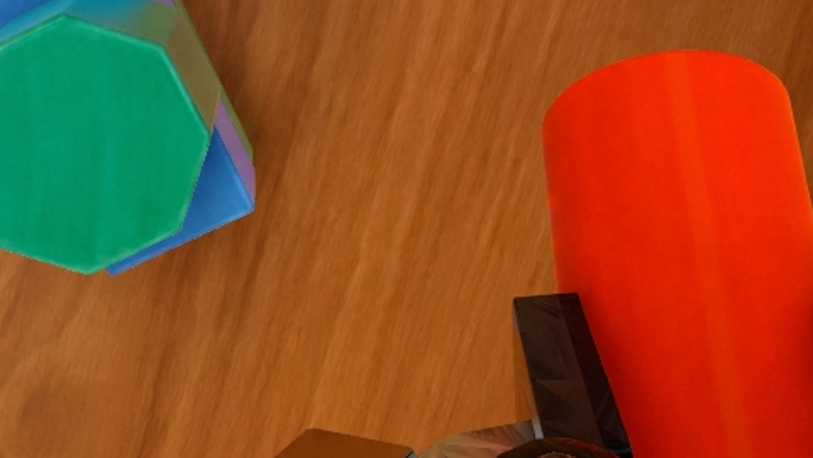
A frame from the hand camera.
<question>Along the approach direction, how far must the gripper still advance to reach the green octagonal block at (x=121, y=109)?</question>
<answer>about 0.061m</answer>
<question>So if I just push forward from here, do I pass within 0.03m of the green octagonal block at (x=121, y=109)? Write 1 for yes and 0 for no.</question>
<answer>0</answer>
